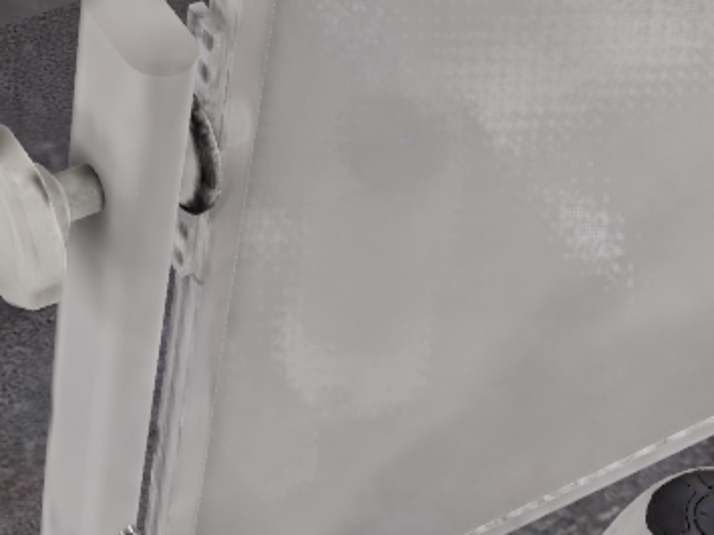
distance from the surface at (11, 401) to the surface at (256, 224) is roughly 1.66 metres
The surface at (11, 401) is at a depth of 2.63 metres.
Between the surface at (242, 31) and the surface at (616, 286), the one lying at greater depth is the surface at (616, 286).
